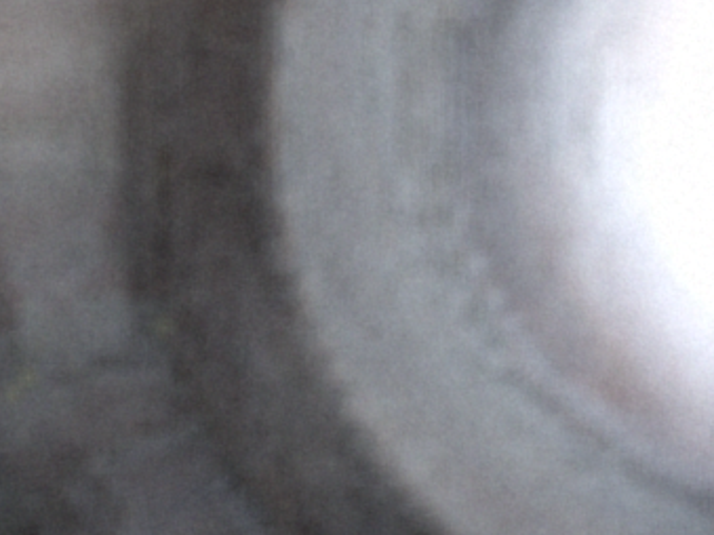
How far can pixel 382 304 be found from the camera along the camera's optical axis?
18.0 cm

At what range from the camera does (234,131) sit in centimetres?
16.7

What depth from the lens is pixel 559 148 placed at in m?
0.189

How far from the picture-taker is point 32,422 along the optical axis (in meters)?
0.190

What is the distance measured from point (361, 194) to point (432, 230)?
0.033ft

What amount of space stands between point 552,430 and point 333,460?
0.088 feet

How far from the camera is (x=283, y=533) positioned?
0.625ft

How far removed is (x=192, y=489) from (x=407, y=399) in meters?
0.028

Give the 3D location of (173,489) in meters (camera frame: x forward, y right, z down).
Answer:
(0.190, -0.021, 0.026)

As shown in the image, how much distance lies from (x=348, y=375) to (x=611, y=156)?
0.042 meters

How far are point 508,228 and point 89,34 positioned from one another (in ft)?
0.176

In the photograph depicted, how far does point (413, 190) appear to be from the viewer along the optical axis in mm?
176

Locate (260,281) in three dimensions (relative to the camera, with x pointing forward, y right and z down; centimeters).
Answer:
(17.5, -1.0, 0.1)

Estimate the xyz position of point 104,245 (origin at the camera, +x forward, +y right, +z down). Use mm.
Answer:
(174, -27, -2)

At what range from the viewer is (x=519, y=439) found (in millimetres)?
190

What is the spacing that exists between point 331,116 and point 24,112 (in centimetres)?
3.2

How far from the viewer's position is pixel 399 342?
0.597 ft

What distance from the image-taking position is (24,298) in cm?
18.1
